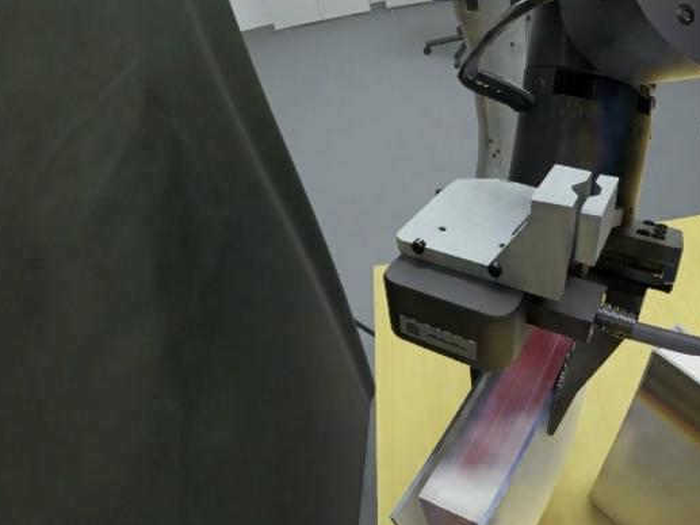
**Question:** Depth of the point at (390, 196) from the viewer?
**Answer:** 212.7 cm

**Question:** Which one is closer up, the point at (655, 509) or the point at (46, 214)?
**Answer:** The point at (655, 509)

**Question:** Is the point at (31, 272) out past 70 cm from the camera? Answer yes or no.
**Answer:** No

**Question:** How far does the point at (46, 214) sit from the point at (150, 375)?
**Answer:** 23.1 cm

